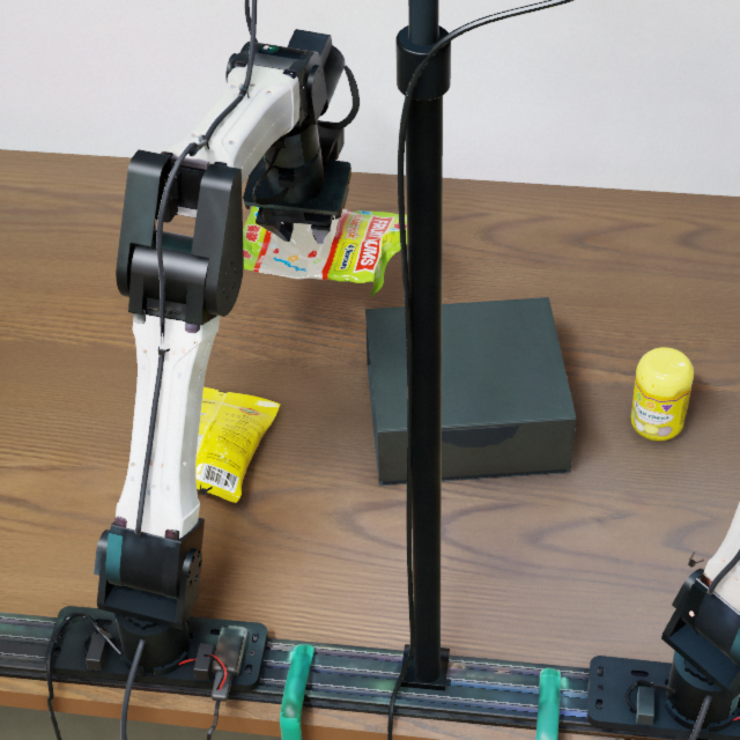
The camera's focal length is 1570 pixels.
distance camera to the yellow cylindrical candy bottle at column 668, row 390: 160 centimeters
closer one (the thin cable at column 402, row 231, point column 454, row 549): the thin cable at column 402, row 231
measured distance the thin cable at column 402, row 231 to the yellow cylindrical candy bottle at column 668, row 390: 66 centimeters
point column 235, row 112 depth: 135 centimeters
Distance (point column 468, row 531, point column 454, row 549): 3 centimeters
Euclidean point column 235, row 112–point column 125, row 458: 47 centimeters
